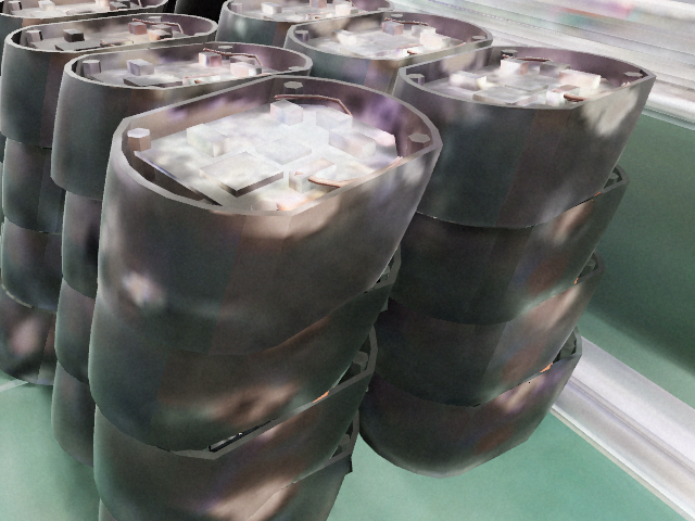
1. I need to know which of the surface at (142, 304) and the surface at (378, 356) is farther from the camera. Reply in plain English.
Depth comparison of the surface at (142, 304) and the surface at (378, 356): the farther is the surface at (378, 356).
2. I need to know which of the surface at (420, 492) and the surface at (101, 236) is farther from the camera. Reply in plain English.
Depth comparison of the surface at (420, 492) and the surface at (101, 236): the farther is the surface at (420, 492).
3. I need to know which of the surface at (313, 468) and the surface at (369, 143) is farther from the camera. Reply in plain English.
Depth comparison of the surface at (313, 468) and the surface at (369, 143): the farther is the surface at (313, 468).
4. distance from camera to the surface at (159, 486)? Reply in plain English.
The distance from the camera to the surface at (159, 486) comes out to 6.8in.
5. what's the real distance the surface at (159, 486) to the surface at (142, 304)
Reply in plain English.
The surface at (142, 304) lies at a distance from the surface at (159, 486) of about 2.2in.
